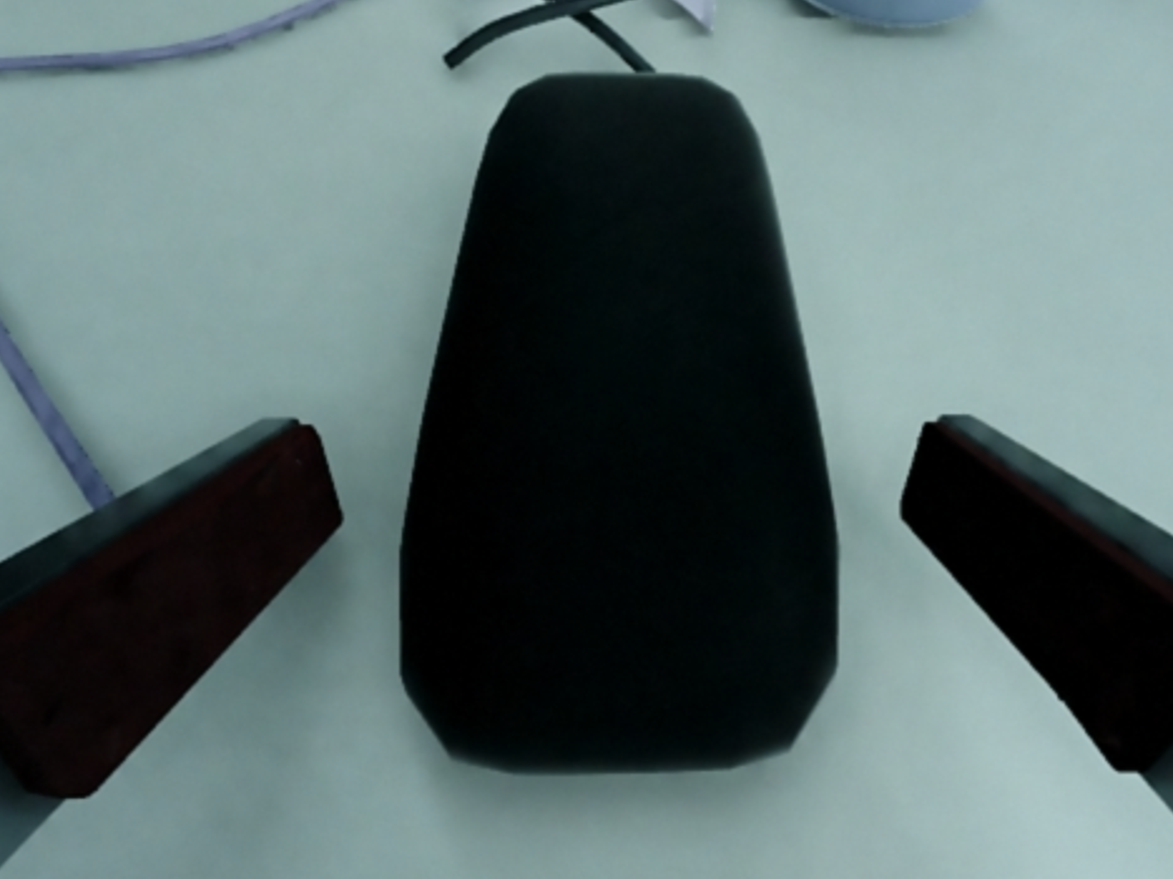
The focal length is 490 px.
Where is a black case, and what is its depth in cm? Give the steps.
Location: (659, 425)
Edge pixels: (422, 423), (820, 423)
Size in pixels = 820 - 422 = 398 px
Actual size ≈ 4.9 cm
Distance from the camera = focal length · actual size / size in pixels = 490 · 4.9 / 398 = 6.0 cm
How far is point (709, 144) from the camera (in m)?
0.079
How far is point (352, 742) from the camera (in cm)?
7.0
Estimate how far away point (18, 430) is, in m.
0.090
